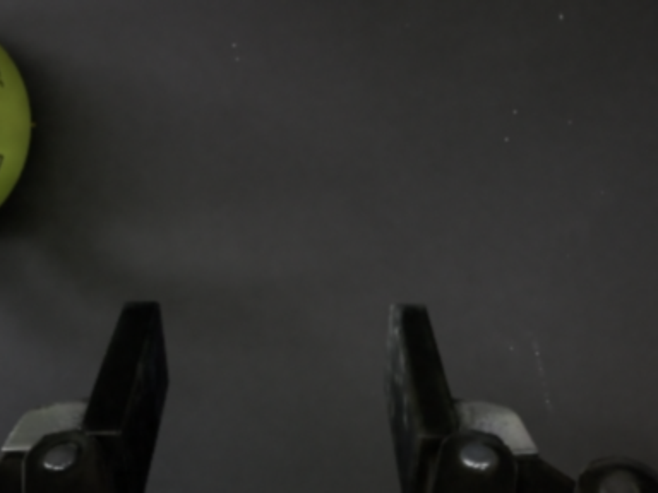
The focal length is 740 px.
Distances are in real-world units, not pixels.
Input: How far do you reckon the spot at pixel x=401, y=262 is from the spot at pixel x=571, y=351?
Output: 0.06 meters
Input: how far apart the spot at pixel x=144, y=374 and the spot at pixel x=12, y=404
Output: 0.16 meters
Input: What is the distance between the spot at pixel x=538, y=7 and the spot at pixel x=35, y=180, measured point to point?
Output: 0.18 meters
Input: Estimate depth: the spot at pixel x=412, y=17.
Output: 0.25 meters
